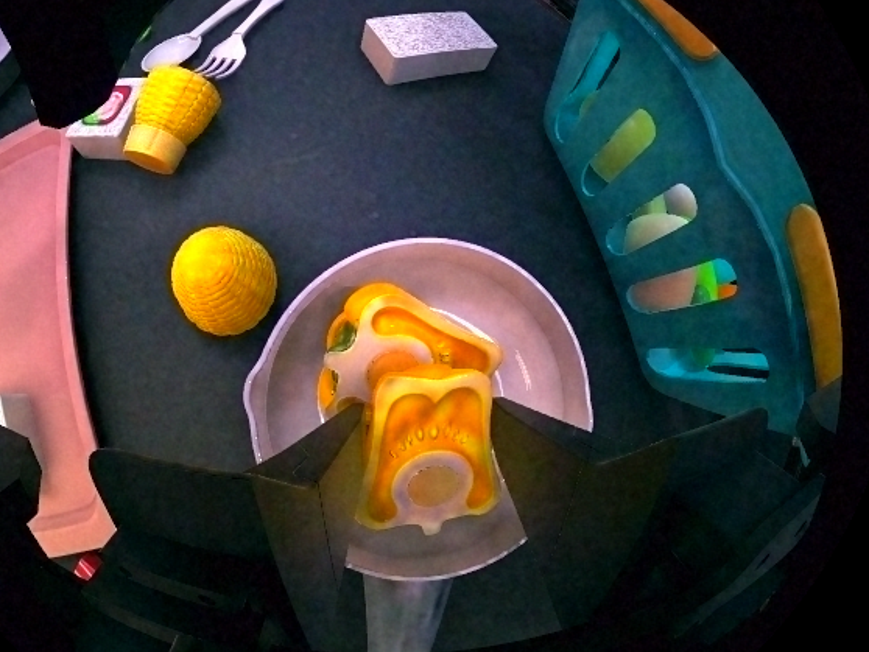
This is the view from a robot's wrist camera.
Q1. Figure out whether the white utensil at (189, 44) lies left or right of the hand. Format: JSON
A1. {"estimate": "left"}

Q2. tcp to the white utensil at (189, 44) along the approach axis, how far
[centimeters] Format: JSON
A2. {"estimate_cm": 7.4}

